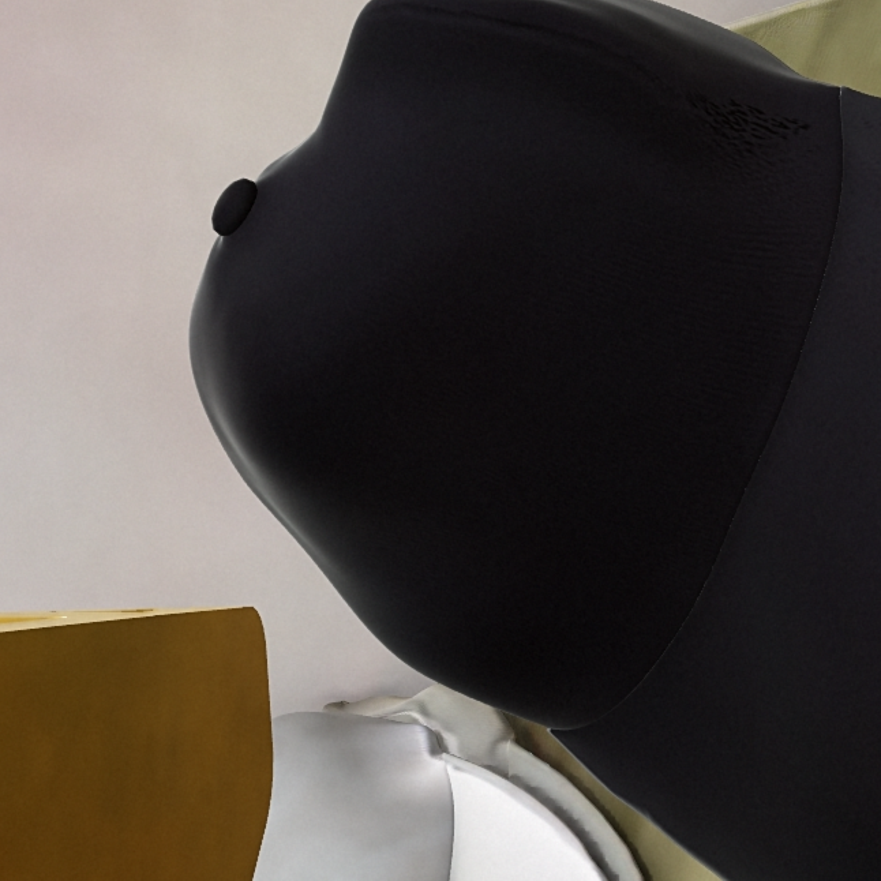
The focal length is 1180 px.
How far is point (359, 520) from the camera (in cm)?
26.3
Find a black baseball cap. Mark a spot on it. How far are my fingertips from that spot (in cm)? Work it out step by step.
Where the fingertips would meet: pixel (666, 678), depth ≈ 8.1 cm
Black baseball cap: pixel (633, 240), depth ≈ 24.3 cm
Forward = object depth − fingertip depth = 24.3 − 8.1 = 16.2 cm
Right of the fingertips ≈ 0.4 cm
Down from the fingertips ≈ -5.1 cm
Straight-line distance = √(forward² + right² + down²) = √(16.2² + 0.4² + (-5.1)²) = 17.0 cm
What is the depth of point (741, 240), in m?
0.24
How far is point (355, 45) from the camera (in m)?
0.27
